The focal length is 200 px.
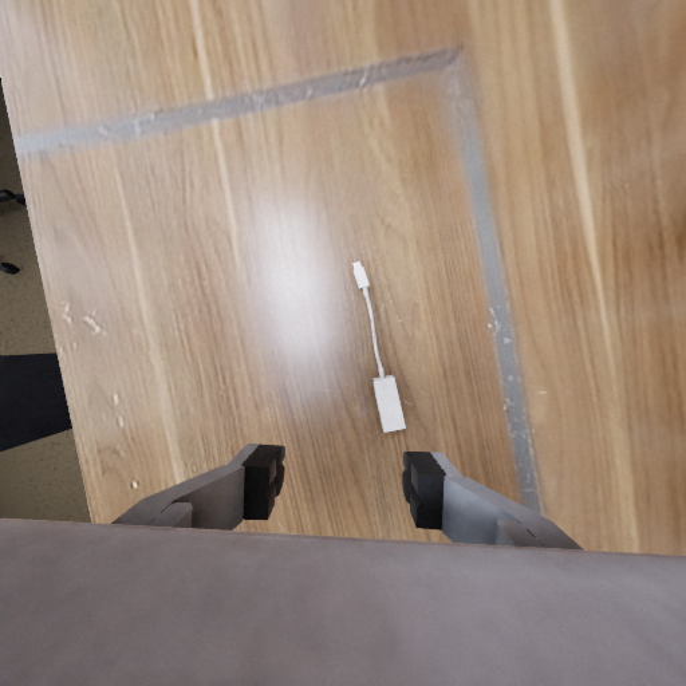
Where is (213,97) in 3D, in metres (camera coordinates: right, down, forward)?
(-0.129, -0.245, 0.203)

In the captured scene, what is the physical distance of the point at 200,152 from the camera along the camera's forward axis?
0.204 m

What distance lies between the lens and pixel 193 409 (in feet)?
0.694

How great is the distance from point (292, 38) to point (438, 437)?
421 millimetres

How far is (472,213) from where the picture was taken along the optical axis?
0.655ft

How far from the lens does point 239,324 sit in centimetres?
20.8

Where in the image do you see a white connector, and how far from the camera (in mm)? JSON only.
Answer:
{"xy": [386, 398], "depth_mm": 191}

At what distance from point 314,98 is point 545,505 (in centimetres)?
46.8

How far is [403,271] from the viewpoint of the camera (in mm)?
203

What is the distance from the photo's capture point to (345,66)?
0.652 ft

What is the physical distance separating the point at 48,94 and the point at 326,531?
0.530 meters

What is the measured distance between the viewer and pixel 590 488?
8.02 inches

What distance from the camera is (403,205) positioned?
20.1 centimetres

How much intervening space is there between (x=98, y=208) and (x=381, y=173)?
290mm

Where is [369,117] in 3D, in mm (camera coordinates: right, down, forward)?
(26, -222, 200)
